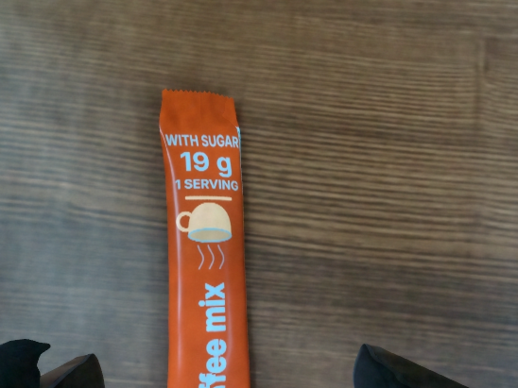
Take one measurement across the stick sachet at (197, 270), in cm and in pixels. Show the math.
Actual size ~ 2.8 cm
Opposite edges: (169, 271), (244, 270)
Size in pixels = sqrt((244 - 169)**2 + (271 - 270)**2) = 75 px
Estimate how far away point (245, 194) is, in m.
0.154
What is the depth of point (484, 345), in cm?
14.5
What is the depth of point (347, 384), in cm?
14.2
